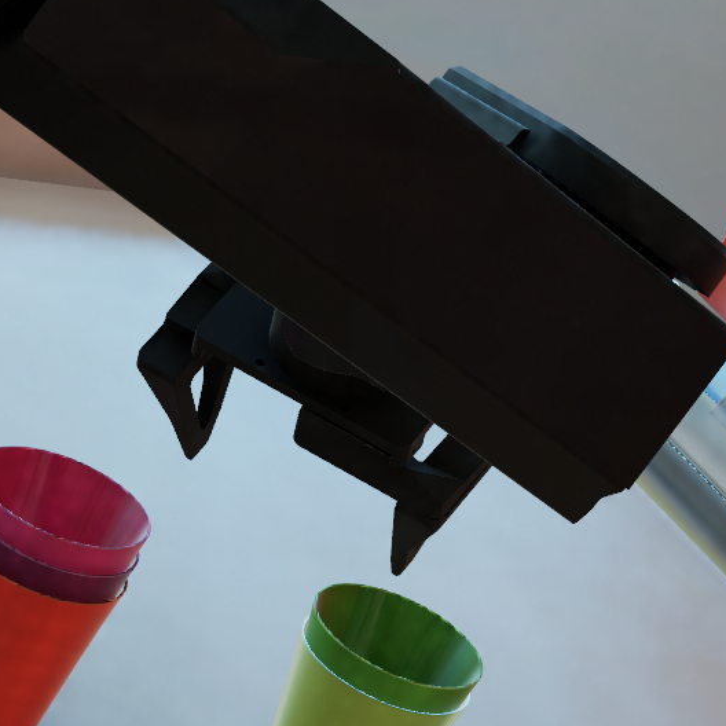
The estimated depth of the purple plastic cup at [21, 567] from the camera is 2.09 m.
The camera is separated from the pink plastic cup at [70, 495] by 2.16 m.
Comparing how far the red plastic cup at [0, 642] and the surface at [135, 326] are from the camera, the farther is the surface at [135, 326].
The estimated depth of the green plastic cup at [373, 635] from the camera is 2.21 m.
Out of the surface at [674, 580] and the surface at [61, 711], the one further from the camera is the surface at [674, 580].
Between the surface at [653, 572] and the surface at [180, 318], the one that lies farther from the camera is the surface at [653, 572].
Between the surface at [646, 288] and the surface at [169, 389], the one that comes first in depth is the surface at [646, 288].
